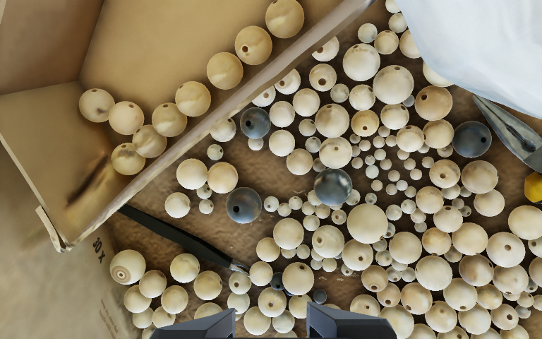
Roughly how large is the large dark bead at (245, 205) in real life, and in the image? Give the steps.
Real size ~ 2.7 cm
Endpoints: (225, 205), (261, 205)
Size in pixels = 261 - 225 = 36 px
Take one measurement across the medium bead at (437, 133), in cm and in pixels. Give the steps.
Real size ~ 1.9 cm
Endpoints: (423, 133), (453, 133)
Size in pixels = 453 - 423 = 30 px
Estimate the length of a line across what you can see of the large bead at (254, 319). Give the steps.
Real size ~ 2.3 cm
Endpoints: (246, 312), (266, 330)
Size in pixels = sqrt((266 - 246)**2 + (330 - 312)**2) = 27 px
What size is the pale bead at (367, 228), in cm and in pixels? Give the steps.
Real size ~ 2.9 cm
Endpoints: (367, 203), (367, 243)
Size in pixels = 243 - 203 = 40 px
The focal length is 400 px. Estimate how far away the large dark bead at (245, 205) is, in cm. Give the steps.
Distance from the camera = focal length * real size / size in pixels = 400 * 2.7 / 36 = 30.0 cm
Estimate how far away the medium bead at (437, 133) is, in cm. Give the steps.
Distance from the camera = focal length * real size / size in pixels = 400 * 1.9 / 30 = 25.3 cm
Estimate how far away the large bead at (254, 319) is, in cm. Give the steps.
Distance from the camera = focal length * real size / size in pixels = 400 * 2.3 / 27 = 34.1 cm
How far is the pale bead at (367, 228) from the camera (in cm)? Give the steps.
Distance from the camera = focal length * real size / size in pixels = 400 * 2.9 / 40 = 29.0 cm
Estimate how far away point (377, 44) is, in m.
0.26
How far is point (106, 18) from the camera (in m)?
0.28
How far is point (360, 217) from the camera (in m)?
0.29
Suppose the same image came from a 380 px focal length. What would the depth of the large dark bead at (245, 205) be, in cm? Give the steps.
Distance from the camera = focal length * real size / size in pixels = 380 * 2.7 / 36 = 28.5 cm
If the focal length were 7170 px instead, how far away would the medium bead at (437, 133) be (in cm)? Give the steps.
Distance from the camera = focal length * real size / size in pixels = 7170 * 1.9 / 30 = 454.1 cm
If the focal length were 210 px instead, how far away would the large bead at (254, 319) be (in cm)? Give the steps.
Distance from the camera = focal length * real size / size in pixels = 210 * 2.3 / 27 = 17.9 cm
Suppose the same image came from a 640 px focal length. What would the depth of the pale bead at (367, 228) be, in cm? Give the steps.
Distance from the camera = focal length * real size / size in pixels = 640 * 2.9 / 40 = 46.4 cm
